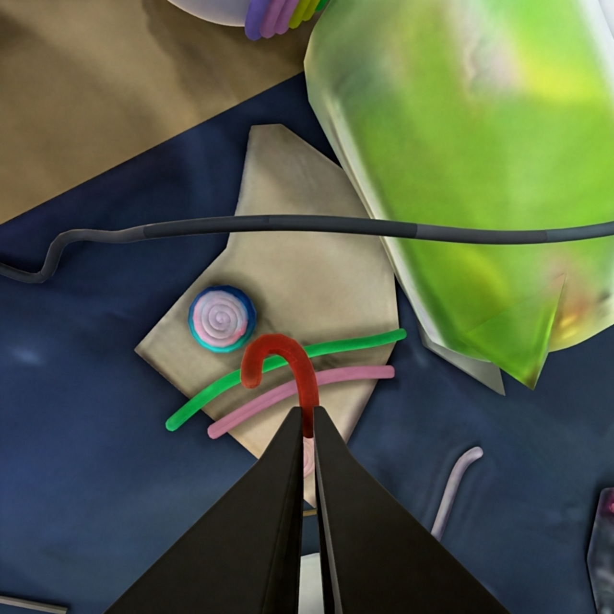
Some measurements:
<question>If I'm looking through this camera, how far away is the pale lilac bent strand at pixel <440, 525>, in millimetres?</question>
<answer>About 202 mm.</answer>
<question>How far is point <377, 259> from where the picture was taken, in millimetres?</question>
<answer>About 189 mm.</answer>
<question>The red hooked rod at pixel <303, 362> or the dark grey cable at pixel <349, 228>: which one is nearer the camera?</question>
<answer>The dark grey cable.</answer>
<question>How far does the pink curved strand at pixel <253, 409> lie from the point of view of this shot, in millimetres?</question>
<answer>About 165 mm.</answer>
